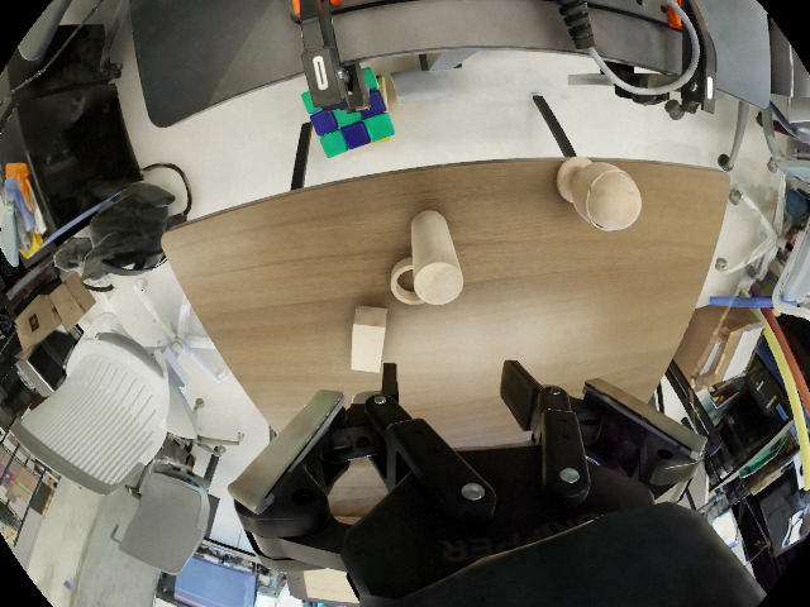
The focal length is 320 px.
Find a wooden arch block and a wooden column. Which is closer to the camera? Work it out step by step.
Wooden arch block: pixel (366, 318), depth ≈ 29.1 cm
Wooden column: pixel (428, 244), depth ≈ 19.8 cm
Depths: 19.8 < 29.1
Closer: wooden column
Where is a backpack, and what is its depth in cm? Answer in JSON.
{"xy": [123, 248], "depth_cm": 77.5}
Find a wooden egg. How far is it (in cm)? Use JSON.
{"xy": [618, 190], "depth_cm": 16.3}
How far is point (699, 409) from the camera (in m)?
0.950
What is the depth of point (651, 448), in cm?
7.2
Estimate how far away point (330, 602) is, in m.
0.428
